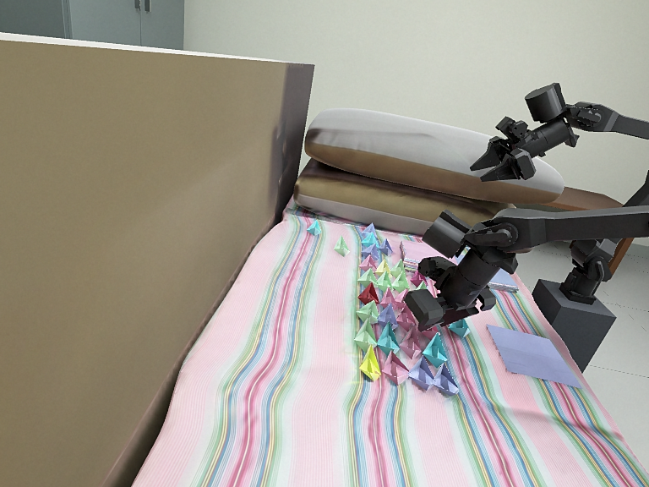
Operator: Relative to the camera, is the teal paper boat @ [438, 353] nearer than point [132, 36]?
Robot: Yes.
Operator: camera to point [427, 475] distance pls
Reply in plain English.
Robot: By my estimate, point [427, 475] is 48.2 centimetres from the camera.
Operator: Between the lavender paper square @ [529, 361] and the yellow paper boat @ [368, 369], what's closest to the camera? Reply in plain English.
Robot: Comparing how far the lavender paper square @ [529, 361] and the yellow paper boat @ [368, 369] are from the camera, the nearer is the yellow paper boat.
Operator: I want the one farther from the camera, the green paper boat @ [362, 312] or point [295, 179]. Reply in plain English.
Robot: Comparing point [295, 179] and the green paper boat @ [362, 312], the more distant object is point [295, 179].
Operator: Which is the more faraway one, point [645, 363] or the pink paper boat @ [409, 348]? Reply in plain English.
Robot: Between point [645, 363] and the pink paper boat @ [409, 348], the object deeper in the scene is point [645, 363].
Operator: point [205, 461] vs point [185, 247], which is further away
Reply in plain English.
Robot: Of point [205, 461] and point [185, 247], the more distant from the viewpoint is point [185, 247].
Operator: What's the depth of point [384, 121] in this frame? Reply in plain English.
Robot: The distance between the lens and point [384, 121] is 115.0 centimetres.
